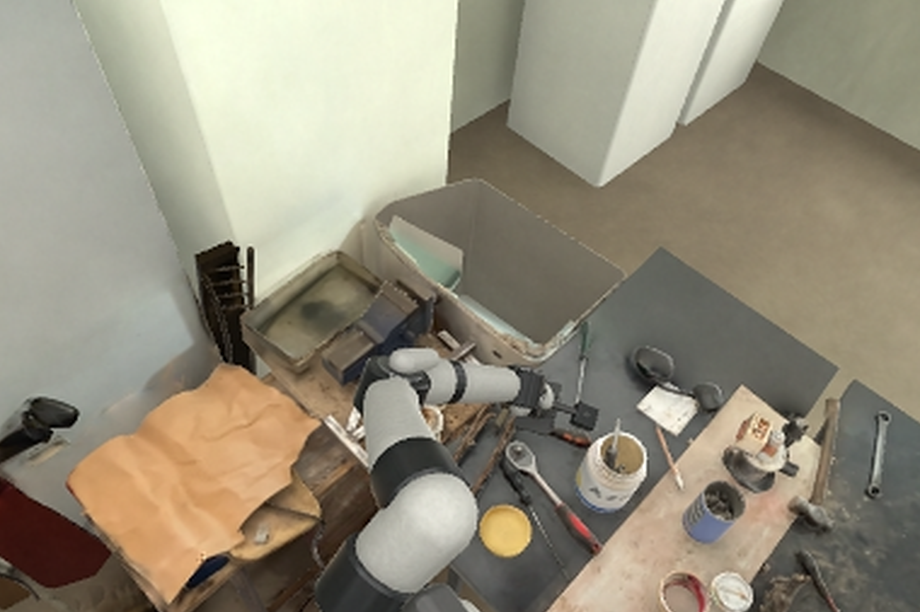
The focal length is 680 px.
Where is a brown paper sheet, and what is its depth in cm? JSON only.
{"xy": [153, 482], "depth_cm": 127.9}
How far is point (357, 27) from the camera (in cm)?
126.4
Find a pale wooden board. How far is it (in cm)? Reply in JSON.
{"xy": [628, 586], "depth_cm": 116.4}
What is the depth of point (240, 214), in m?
1.357
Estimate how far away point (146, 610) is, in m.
1.840
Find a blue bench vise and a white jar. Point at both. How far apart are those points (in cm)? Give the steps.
Blue bench vise: pixel (407, 320), depth ≈ 139.2 cm
White jar: pixel (611, 492), depth ≈ 115.9 cm
Difference across the image ≈ 47.7 cm
Depth difference = 139.2 - 115.9 = 23.3 cm
Total distance = √(difference across the image² + depth difference²) = √(47.7² + 23.3²) = 53.1 cm
